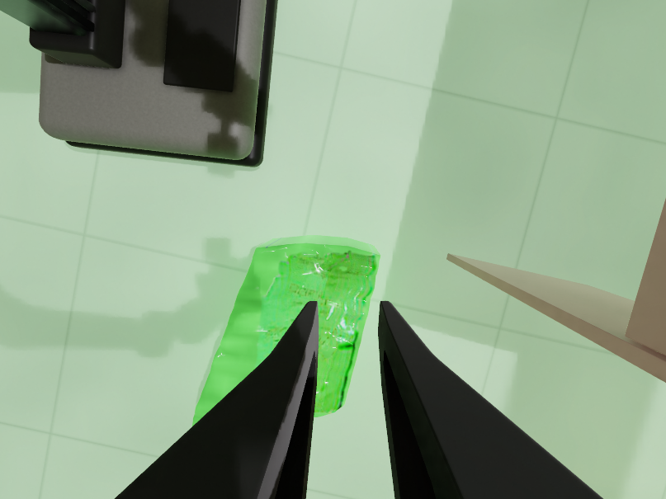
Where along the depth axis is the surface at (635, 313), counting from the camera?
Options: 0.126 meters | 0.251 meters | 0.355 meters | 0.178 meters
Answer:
0.355 meters
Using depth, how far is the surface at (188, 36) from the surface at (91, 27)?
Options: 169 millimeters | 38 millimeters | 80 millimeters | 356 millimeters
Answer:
169 millimeters
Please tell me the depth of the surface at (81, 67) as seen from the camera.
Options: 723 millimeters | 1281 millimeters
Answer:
723 millimeters
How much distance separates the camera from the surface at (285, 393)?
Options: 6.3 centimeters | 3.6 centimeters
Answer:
6.3 centimeters
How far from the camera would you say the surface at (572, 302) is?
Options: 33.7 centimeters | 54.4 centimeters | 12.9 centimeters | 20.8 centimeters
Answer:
54.4 centimeters
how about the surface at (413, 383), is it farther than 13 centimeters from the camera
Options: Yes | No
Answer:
No
